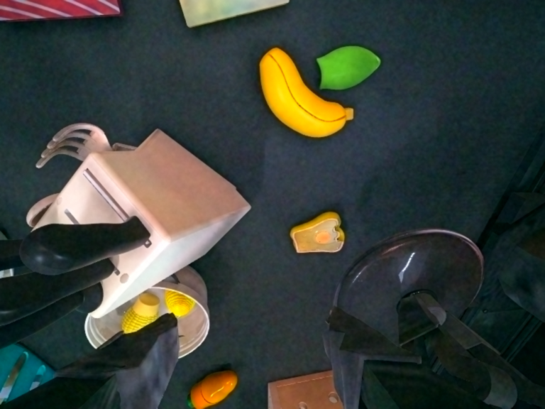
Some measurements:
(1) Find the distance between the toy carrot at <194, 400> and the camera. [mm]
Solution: 404 mm
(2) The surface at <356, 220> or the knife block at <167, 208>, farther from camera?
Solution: the surface at <356, 220>
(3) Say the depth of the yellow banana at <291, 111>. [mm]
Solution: 222 mm
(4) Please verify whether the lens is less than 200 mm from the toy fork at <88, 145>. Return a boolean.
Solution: true
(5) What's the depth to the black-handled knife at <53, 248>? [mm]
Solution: 92 mm
